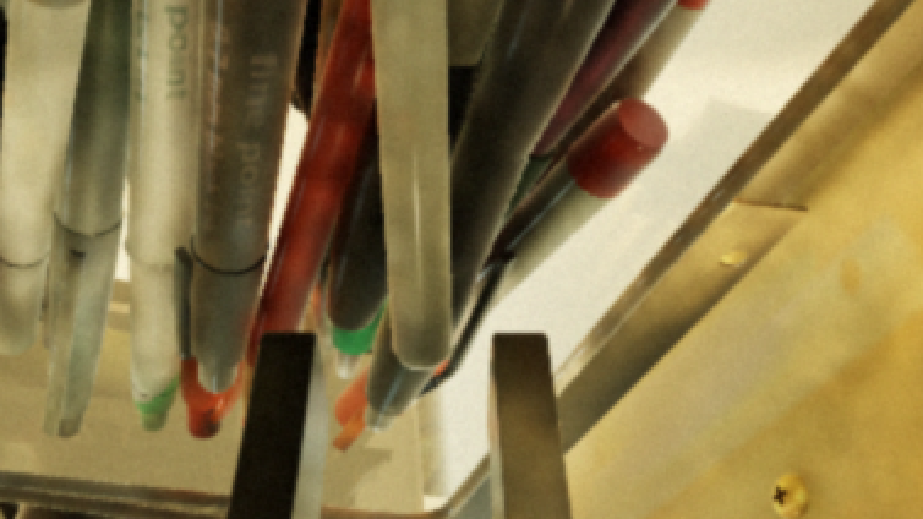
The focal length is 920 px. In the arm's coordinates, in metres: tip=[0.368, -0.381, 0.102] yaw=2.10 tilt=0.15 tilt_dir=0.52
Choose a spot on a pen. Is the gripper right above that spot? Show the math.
Pen: at (417, 216)
Spot straight below the gripper: (410, 353)
Error right in the picture ≈ 0.001 m
Error up in the picture ≈ 0.022 m
Picture right, in the arm's axes = (cos(yaw), sin(yaw)) = (cos(2.10), sin(2.10)) = (-0.505, 0.863)
Picture up, in the arm's axes = (-sin(yaw), cos(yaw)) = (-0.863, -0.505)
Move = error right × picture right + error up × picture up = 0.001 × (-0.505, 0.863) + 0.022 × (-0.863, -0.505) = (-0.019, -0.010) m
Goal = tip + move = (0.368, -0.381) + (-0.019, -0.010) = (0.349, -0.391) m
Length of the move = √((-0.019)² + (-0.010)²) = 0.021 m
Lined up (within 0.02 m)? 0.021 ≥ 0.02, so no
